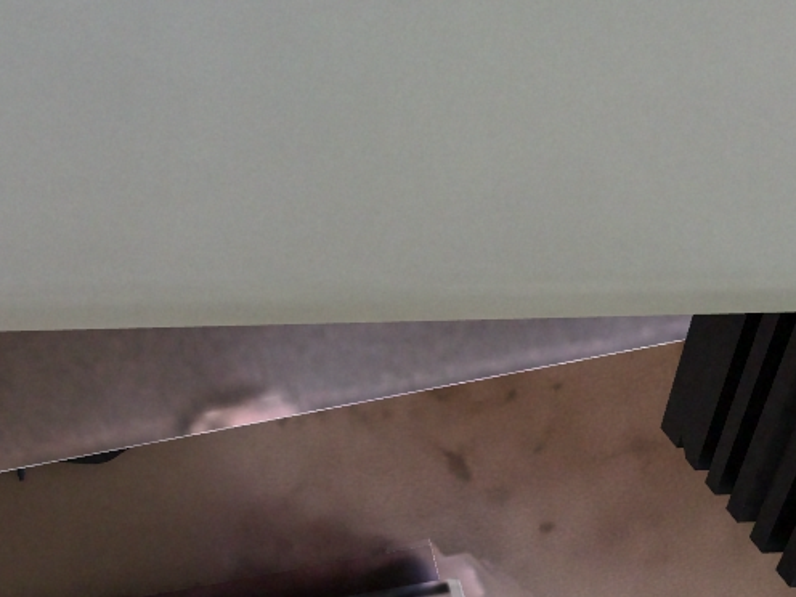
Question: Estimate the left/right move needed to align the gripper with point (199, 368). Reply in plain English.
Answer: 3.0 cm left or so.

Question: Is the separation between point (87, 432) and the tool tip below 6.8 cm? True or false?
Answer: False.

Question: How far off is point (414, 334) from the hand's fingertips? Reply in plain English.
Answer: Approximately 8.8 cm.

Question: Give me the depth of point (199, 368). Reply in plain English.
Answer: Roughly 15.9 cm.

